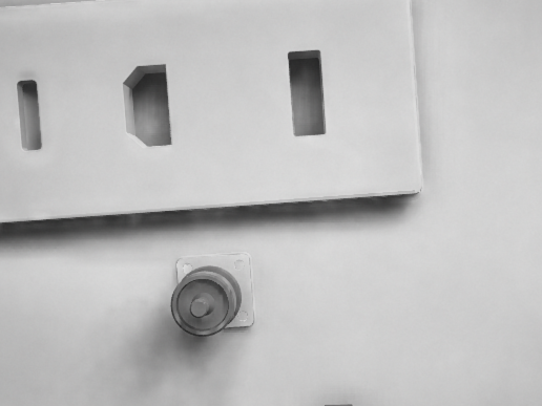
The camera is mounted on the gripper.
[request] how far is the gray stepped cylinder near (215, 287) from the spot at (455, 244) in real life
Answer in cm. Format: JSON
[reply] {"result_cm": 6.1}
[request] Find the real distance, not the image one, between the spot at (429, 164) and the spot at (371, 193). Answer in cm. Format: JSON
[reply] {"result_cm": 1.8}
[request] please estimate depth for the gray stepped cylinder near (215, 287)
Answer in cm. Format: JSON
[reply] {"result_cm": 19.3}
